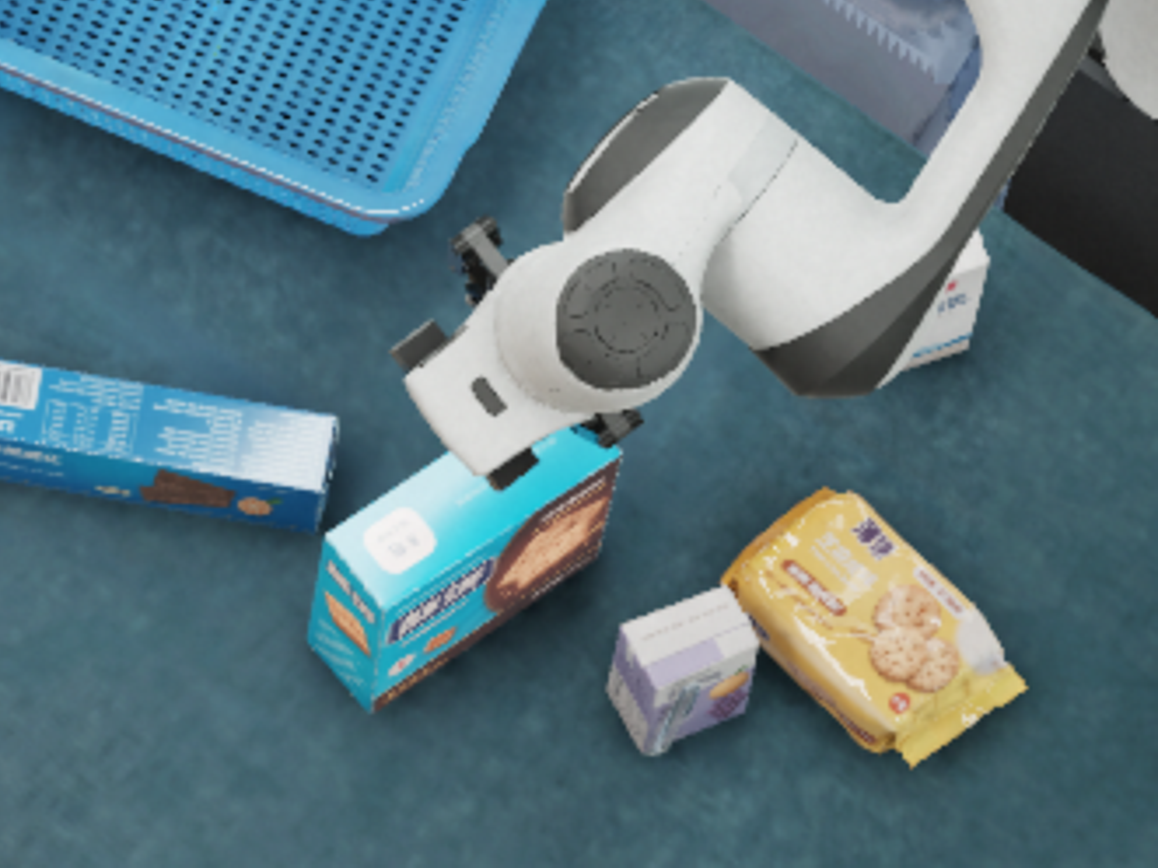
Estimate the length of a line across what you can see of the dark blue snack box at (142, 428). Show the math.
Actual size: about 6.9 cm
Edges: (130, 503), (150, 385)
Size in the image = sqrt((150 - 130)^2 + (503 - 385)^2) = 120 px
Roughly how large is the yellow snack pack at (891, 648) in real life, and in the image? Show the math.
Actual size: about 15.2 cm
Edges: (770, 527), (968, 725)
Size in the image = sqrt((968 - 770)^2 + (725 - 527)^2) = 280 px
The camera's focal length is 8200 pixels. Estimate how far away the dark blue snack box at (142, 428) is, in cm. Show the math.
Distance from the camera = focal length * actual size / size in the image = 8200 * 6.9 / 120 = 471.5 cm
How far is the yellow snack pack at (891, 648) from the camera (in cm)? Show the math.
Distance from the camera = focal length * actual size / size in the image = 8200 * 15.2 / 280 = 445.1 cm
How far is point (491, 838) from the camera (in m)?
4.410
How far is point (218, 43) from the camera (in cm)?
463.2
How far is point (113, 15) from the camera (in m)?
4.639
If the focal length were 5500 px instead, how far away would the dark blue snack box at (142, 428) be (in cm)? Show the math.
Distance from the camera = focal length * actual size / size in the image = 5500 * 6.9 / 120 = 316.2 cm
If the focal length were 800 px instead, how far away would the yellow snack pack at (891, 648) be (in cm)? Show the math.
Distance from the camera = focal length * actual size / size in the image = 800 * 15.2 / 280 = 43.4 cm
